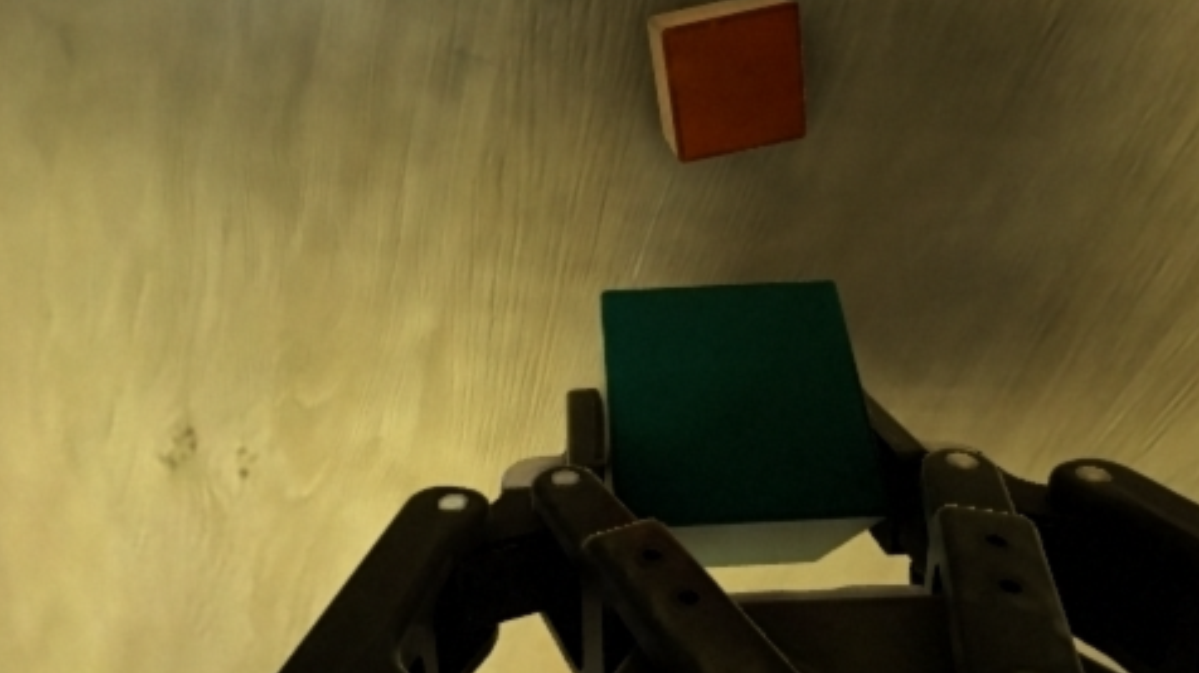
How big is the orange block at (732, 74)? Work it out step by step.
Physical span: about 4.5 cm
Edge pixels: (718, 2), (747, 151)
Apparent span = sqrt((747 - 718)^2 + (151 - 2)^2) = 152 px
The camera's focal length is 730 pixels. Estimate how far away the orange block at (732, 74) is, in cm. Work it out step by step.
Distance from the camera = focal length * physical span / apparent span = 730 * 4.5 / 152 = 21.6 cm
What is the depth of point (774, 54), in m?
0.207
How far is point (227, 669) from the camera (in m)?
0.373
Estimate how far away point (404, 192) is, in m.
0.263
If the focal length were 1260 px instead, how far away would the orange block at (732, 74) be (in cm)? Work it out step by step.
Distance from the camera = focal length * physical span / apparent span = 1260 * 4.5 / 152 = 37.3 cm
